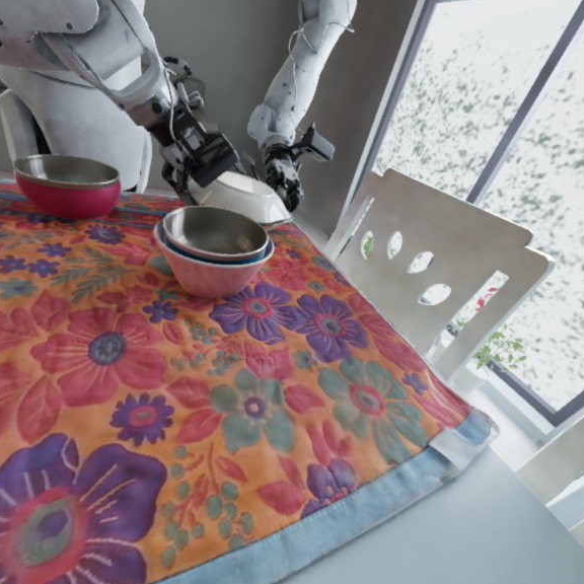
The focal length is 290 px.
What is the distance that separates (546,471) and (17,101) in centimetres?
95.3

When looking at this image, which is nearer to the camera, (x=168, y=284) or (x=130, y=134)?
(x=168, y=284)

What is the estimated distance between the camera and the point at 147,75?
392 mm

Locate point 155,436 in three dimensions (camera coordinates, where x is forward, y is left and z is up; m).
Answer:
(0.217, 0.100, -0.107)

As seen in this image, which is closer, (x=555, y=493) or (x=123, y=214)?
(x=555, y=493)

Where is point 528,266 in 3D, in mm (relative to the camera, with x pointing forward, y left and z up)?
(383, -319, 34)

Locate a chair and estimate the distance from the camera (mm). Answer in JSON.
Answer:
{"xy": [461, 236], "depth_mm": 458}

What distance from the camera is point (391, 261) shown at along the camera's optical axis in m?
0.557

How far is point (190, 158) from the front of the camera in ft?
1.199

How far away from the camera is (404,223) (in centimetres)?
54.3

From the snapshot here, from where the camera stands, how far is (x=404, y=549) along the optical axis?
0.204 metres

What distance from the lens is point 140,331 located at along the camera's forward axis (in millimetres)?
291

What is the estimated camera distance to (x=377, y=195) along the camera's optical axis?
59.5 centimetres

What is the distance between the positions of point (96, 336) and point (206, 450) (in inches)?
6.14

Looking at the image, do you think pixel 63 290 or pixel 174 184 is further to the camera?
pixel 174 184

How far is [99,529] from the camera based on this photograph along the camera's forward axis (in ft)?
0.558

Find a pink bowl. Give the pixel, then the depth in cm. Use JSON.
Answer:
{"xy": [191, 274], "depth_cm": 32.0}

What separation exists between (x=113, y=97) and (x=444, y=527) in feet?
1.864

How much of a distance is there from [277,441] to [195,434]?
6.5 centimetres
